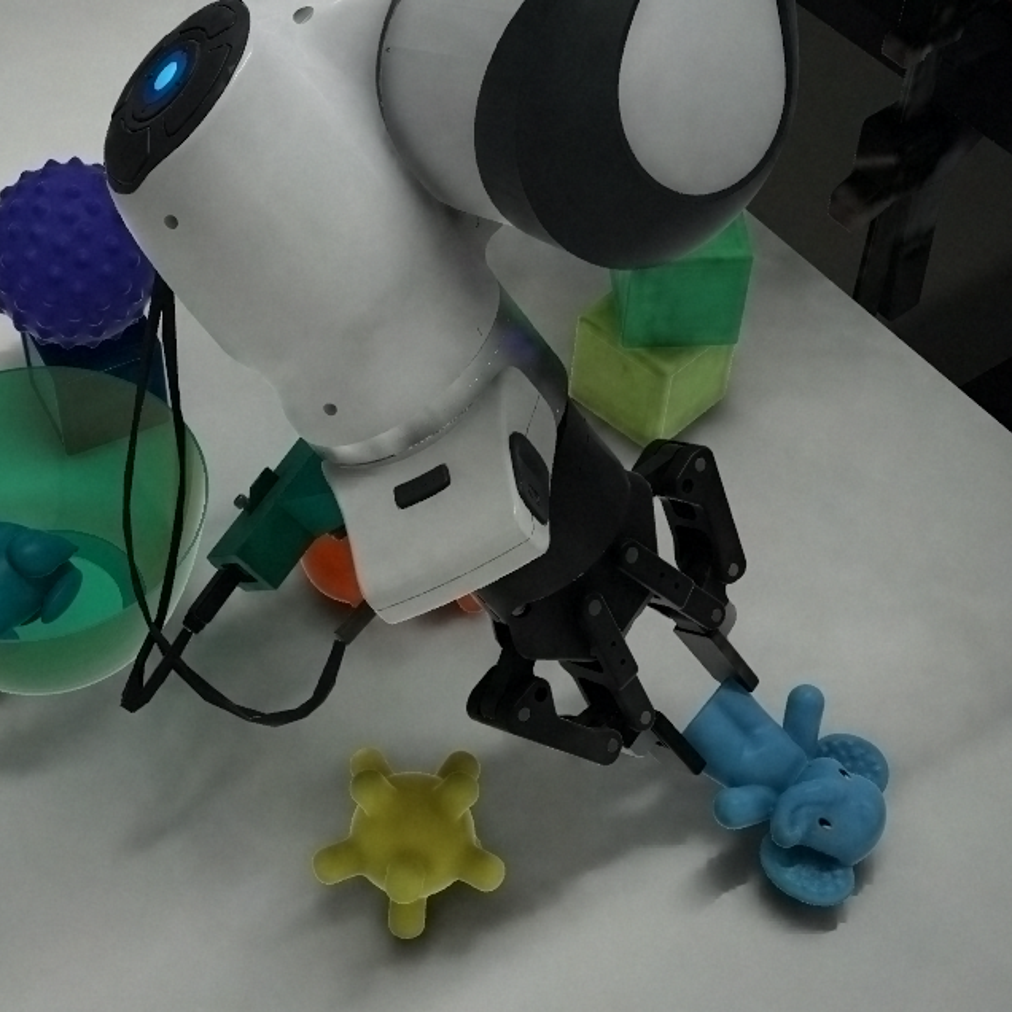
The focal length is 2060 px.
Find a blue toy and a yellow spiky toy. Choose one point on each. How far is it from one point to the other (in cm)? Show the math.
Blue toy: at (796, 770), depth ≈ 82.1 cm
Yellow spiky toy: at (411, 828), depth ≈ 78.9 cm
Gap across the image ≈ 15.6 cm
Depth gap = 82.1 − 78.9 = 3.2 cm
Total distance = √(gap across the image² + depth gap²) = √(15.6² + 3.2²) = 15.9 cm
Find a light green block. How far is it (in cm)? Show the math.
Location: (650, 377)
Opposite edges: (574, 345), (711, 405)
Size in the image = √((711 − 574)² + (405 − 345)²) = 150 px
Real size ≈ 7.4 cm
Depth = focal length × real size ÷ size in the image = 2060 × 7.4 ÷ 150 = 101.6 cm
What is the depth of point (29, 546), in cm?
88.6
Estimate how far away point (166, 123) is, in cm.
63.5
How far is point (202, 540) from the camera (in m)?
0.96
